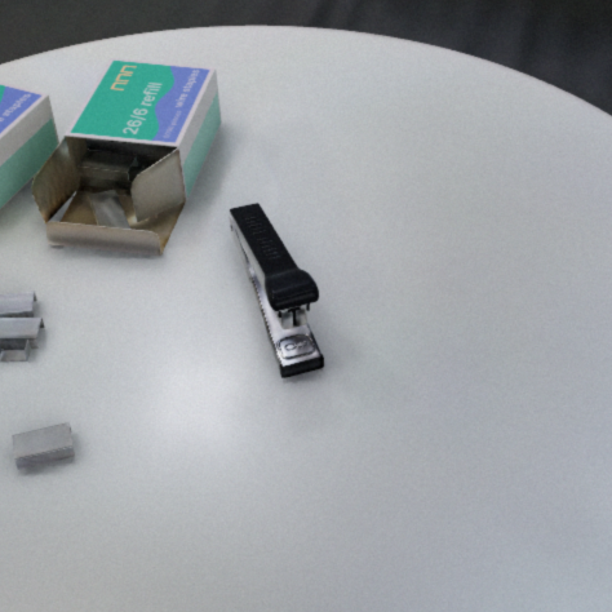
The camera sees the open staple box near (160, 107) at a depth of 55.3 cm.
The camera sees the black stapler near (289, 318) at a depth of 46.4 cm.
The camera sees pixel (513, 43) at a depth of 81.1 cm.
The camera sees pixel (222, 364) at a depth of 48.1 cm.
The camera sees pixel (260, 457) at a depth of 44.7 cm.
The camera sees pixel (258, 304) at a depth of 49.7 cm.
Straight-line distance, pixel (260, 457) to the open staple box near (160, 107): 19.1 cm.
